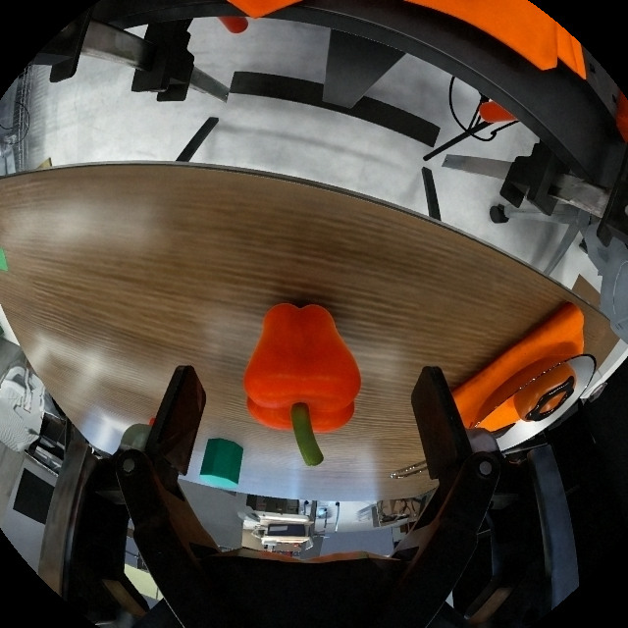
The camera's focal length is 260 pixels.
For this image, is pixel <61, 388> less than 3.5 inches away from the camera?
no
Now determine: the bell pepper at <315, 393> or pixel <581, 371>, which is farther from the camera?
pixel <581, 371>
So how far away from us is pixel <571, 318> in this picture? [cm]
roughly 11.6 centimetres
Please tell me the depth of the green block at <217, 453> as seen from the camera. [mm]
roughly 209 millimetres
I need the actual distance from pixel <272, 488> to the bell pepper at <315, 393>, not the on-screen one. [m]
roughly 0.337 metres
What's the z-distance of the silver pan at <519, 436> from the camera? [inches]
roughly 7.3 inches
